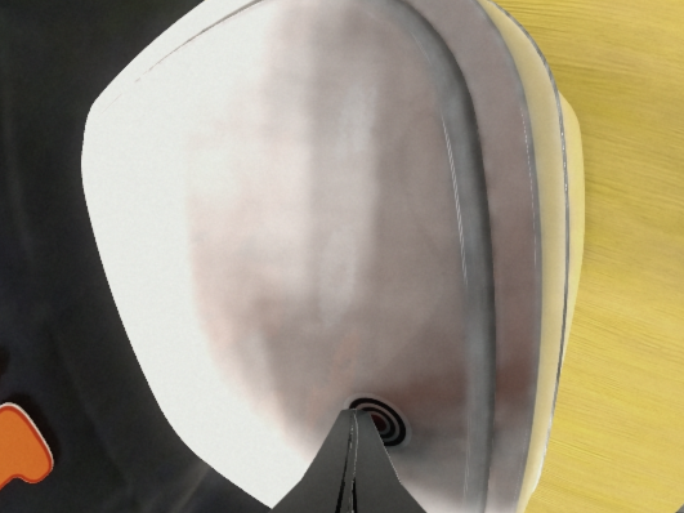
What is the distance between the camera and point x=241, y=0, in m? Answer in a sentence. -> Its depth is about 0.073m.
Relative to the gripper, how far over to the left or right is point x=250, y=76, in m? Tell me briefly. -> About 0.021m to the left, I think.
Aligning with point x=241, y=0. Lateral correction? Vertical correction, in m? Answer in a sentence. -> I'd say 0.026m to the left and 0.104m up.
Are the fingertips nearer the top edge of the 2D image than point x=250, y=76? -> No.
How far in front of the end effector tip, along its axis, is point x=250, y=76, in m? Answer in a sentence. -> Point x=250, y=76 is 0.016m ahead.
